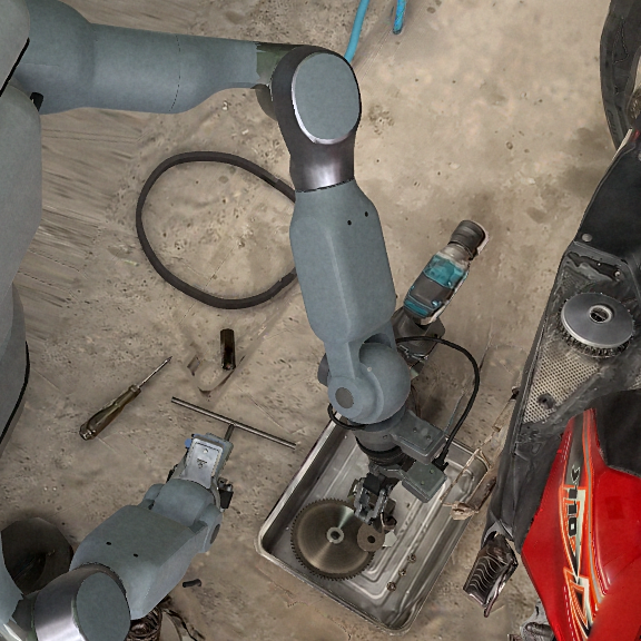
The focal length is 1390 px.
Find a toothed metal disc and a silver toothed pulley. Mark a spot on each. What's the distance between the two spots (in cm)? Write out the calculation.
Toothed metal disc: at (317, 526), depth ~ 200.1 cm
Silver toothed pulley: at (618, 331), depth ~ 185.8 cm
Gap across the image ~ 48.3 cm
Depth gap = 200.1 - 185.8 = 14.3 cm
Straight-line distance = sqrt(gap across the image**2 + depth gap**2) = sqrt(48.3**2 + 14.3**2) = 50.4 cm
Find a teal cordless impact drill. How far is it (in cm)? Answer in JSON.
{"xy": [418, 309], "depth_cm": 195.8}
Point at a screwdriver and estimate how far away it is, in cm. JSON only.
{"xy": [104, 422], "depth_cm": 204.3}
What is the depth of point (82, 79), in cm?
143.8
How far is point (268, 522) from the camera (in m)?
1.97
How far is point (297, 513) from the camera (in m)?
2.02
